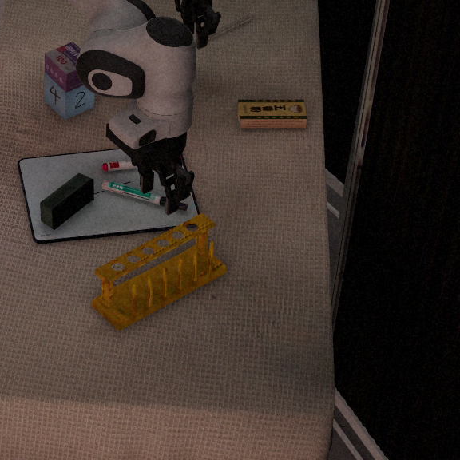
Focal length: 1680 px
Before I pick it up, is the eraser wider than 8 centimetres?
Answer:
Nope.
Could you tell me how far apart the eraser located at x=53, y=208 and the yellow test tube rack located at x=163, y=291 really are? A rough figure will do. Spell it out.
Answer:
Twenty-six centimetres.
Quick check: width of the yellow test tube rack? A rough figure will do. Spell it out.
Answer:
Eleven centimetres.
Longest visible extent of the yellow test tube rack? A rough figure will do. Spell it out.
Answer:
Twenty-three centimetres.
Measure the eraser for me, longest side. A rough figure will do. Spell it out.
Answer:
Twelve centimetres.
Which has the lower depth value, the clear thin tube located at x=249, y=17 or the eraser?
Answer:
The eraser.
